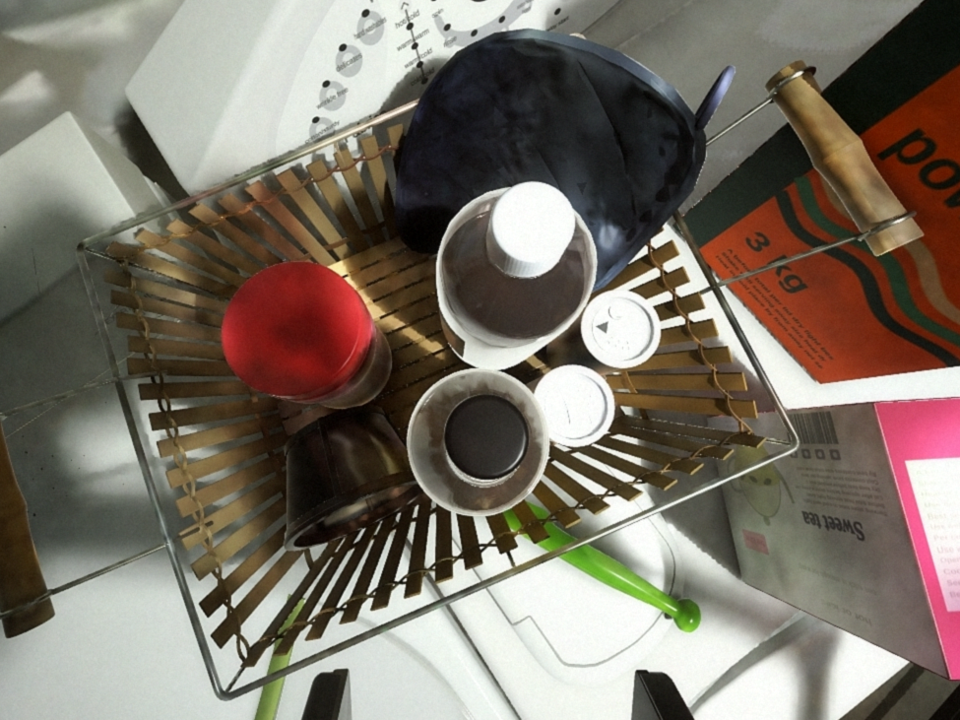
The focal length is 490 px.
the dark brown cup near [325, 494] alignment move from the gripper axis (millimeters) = left by 68, down by 35
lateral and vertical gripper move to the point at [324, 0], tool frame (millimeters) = left by 73, up by 230
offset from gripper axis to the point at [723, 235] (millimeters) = right by 192, up by 103
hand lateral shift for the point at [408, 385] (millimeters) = left by 30
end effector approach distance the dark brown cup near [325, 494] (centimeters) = 15.4
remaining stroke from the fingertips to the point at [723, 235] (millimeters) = 267
